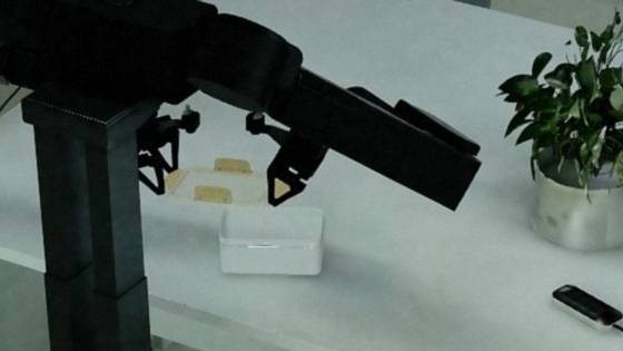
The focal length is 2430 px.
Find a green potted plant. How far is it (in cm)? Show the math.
Location: (590, 173)
Edges: (579, 62), (620, 246)
Apparent span = √((620 − 579)² + (246 − 62)²) = 189 px
Real span ≈ 31.3 cm
Depth = focal length × real span / apparent span = 2430 × 31.3 / 189 = 402.4 cm
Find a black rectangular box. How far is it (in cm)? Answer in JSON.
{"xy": [561, 296], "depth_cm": 388.6}
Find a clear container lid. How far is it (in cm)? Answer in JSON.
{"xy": [234, 188], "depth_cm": 398.9}
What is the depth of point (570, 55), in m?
4.644
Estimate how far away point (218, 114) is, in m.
4.452
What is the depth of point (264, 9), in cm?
481.7
